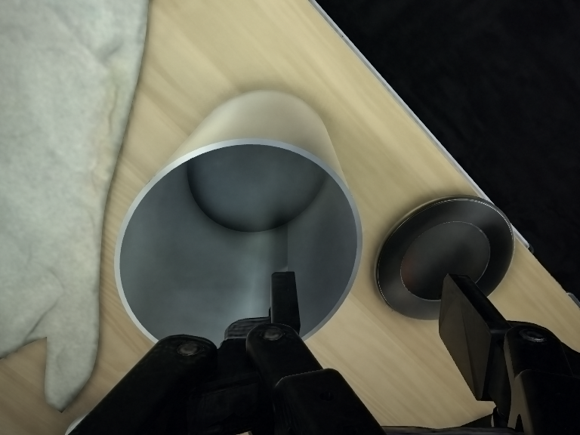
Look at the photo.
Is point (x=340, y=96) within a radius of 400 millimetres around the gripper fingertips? yes
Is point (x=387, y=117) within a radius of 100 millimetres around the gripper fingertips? no
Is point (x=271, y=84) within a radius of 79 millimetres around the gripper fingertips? no
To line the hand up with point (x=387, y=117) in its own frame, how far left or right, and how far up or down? 43 millimetres to the right, 34 millimetres up
